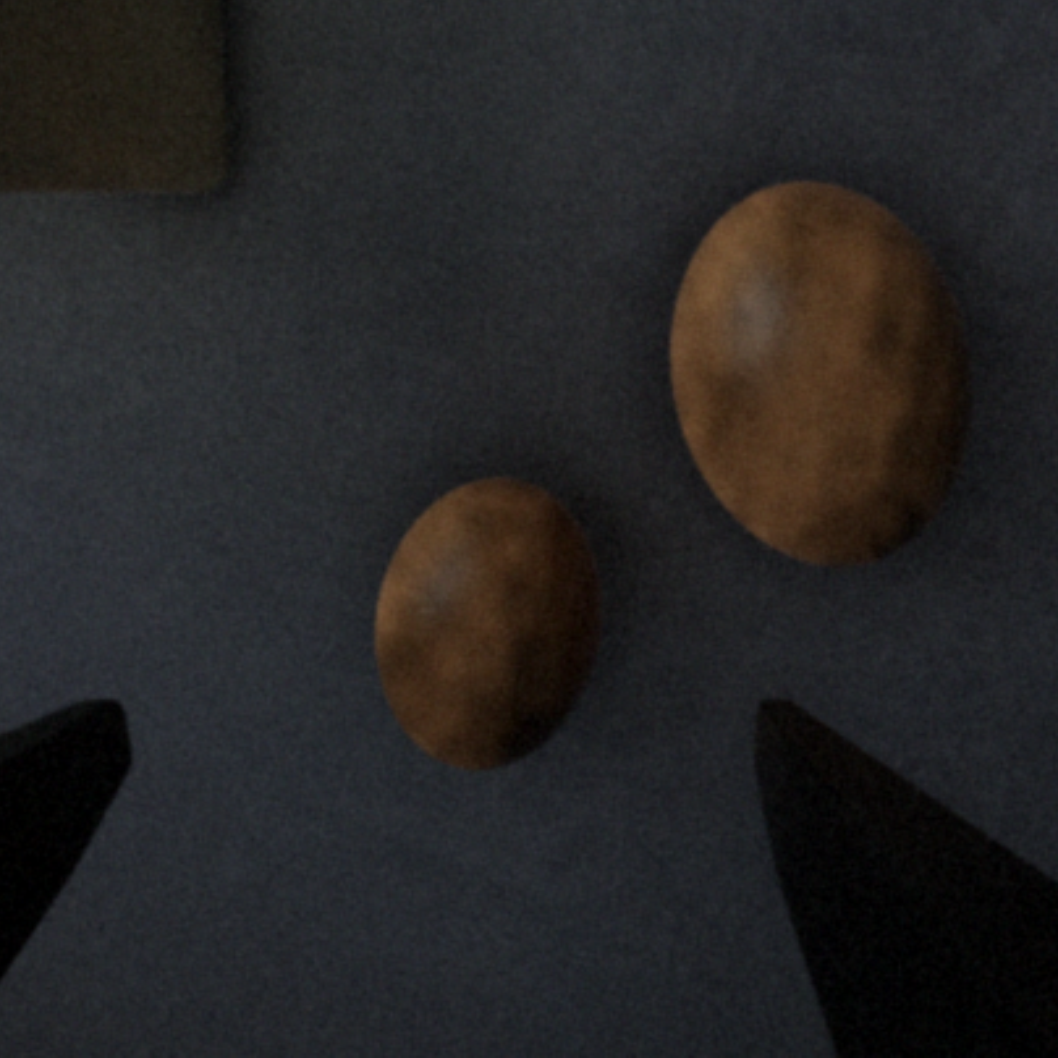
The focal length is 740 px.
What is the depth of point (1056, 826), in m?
0.159
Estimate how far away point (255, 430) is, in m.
0.168
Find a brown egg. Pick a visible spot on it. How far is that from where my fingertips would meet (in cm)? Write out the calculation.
Where the fingertips would meet: pixel (441, 736), depth ≈ 10.1 cm
Brown egg: pixel (797, 391), depth ≈ 9.6 cm
Ahead = object depth - fingertip depth = 9.6 - 10.1 = -0.5 cm
Right of the fingertips ≈ 4.7 cm
Down from the fingertips ≈ -4.6 cm
Distance = √(ahead² + right² + down²) = √((-0.5)² + 4.7² + (-4.6)²) = 6.6 cm
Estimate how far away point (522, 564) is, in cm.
12.5
